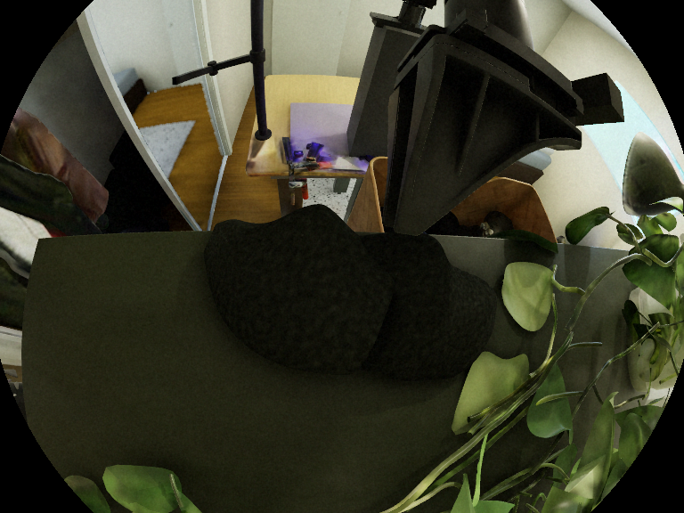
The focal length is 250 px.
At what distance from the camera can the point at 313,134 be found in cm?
86.2

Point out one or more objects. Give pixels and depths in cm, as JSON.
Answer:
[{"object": "potted trailing plant", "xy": [484, 399], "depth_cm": 14.1}]

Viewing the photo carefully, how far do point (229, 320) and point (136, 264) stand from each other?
101mm

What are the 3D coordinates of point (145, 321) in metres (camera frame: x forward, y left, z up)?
(0.128, 0.136, -0.045)

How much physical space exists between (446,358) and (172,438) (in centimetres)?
18.8

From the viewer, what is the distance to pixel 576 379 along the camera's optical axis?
0.16 meters

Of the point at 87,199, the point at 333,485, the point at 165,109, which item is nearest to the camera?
the point at 333,485

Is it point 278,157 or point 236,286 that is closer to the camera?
point 236,286

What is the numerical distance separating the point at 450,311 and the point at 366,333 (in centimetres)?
5.8

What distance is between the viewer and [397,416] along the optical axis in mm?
136

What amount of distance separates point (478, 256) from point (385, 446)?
16.6cm

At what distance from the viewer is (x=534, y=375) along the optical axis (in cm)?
13.2

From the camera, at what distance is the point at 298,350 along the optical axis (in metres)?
0.10

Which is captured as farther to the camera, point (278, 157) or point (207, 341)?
point (278, 157)

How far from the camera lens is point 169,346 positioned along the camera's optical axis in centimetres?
12.7

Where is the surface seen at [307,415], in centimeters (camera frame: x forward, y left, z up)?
(12.8, 2.1, -9.8)

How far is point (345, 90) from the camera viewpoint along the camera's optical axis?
1.02 metres

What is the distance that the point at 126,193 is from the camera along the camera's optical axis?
1131 mm
